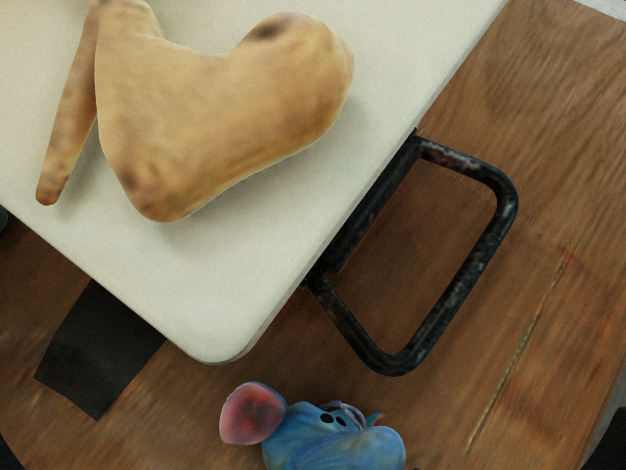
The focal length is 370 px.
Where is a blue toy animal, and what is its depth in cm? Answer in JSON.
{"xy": [271, 417], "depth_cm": 14.5}
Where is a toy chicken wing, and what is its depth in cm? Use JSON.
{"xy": [165, 167], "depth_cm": 6.8}
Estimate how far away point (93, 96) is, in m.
0.083
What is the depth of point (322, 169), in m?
0.088
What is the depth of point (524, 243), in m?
0.189
